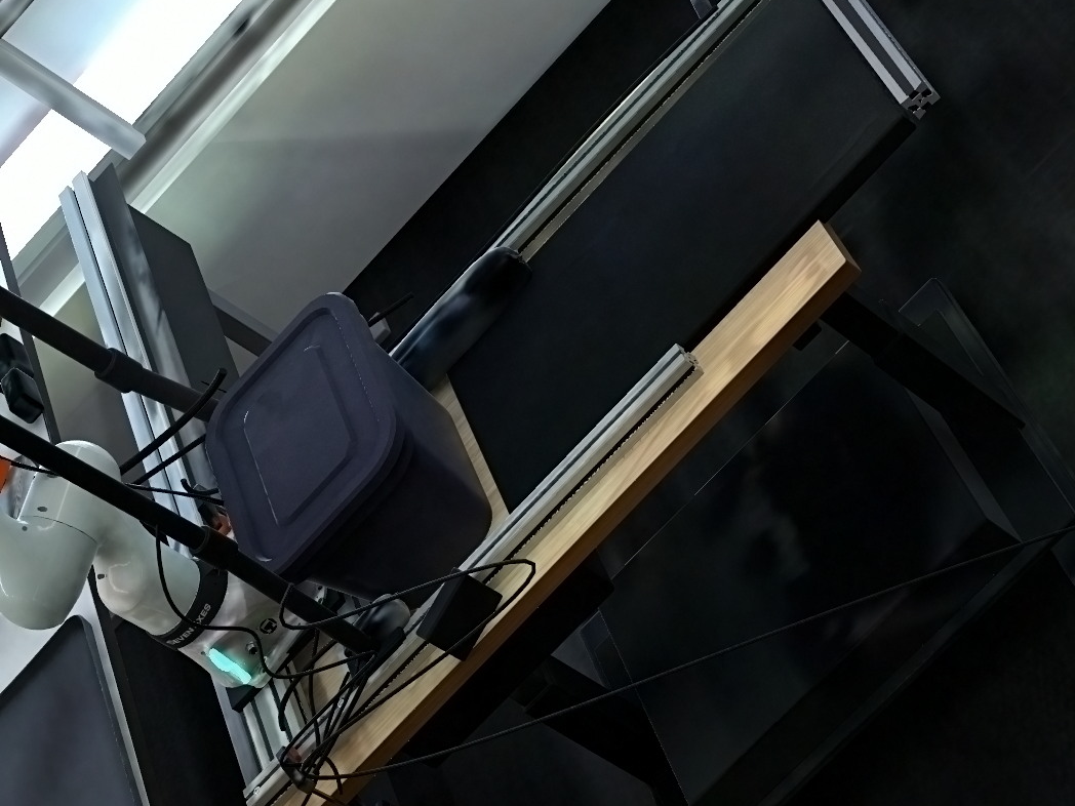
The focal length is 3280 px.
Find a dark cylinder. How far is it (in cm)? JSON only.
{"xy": [415, 356], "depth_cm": 440.8}
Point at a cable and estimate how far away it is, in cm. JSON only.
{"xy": [158, 535], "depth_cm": 395.4}
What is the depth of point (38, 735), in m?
4.736
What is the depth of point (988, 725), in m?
4.492
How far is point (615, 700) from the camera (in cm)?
470.4
